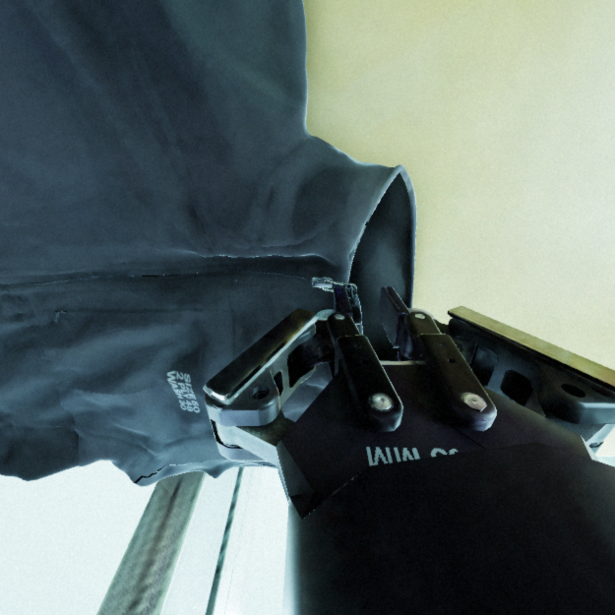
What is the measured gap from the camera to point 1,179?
0.600 feet

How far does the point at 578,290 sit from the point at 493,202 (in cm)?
12.0

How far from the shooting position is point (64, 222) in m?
0.20

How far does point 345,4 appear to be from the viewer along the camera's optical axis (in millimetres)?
146

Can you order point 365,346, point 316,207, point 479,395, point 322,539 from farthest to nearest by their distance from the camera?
point 316,207 → point 365,346 → point 479,395 → point 322,539

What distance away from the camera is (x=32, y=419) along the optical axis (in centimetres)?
28.4

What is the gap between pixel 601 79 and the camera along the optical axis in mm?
159

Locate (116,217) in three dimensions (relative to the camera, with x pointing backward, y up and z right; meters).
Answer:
(-0.190, 0.064, -0.136)

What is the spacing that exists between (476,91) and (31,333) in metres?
0.39

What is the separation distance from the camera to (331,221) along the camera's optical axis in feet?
0.47

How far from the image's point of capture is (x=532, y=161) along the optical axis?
18.1cm

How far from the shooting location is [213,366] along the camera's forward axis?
228mm

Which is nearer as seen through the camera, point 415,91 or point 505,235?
point 415,91

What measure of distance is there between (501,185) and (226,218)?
7.58 inches

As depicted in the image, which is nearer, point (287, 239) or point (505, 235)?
point (287, 239)

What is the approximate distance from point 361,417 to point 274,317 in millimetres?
138

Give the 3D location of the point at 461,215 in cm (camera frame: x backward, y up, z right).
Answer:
(-19.9, 6.9, 11.6)

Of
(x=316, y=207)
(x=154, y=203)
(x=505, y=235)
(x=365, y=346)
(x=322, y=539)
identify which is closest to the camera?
(x=322, y=539)

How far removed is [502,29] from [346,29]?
89mm

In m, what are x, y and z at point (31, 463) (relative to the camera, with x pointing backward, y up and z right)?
(-0.292, -0.168, -0.296)

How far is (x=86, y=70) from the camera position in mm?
150

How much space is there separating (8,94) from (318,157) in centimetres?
18.9

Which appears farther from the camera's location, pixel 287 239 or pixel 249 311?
pixel 249 311
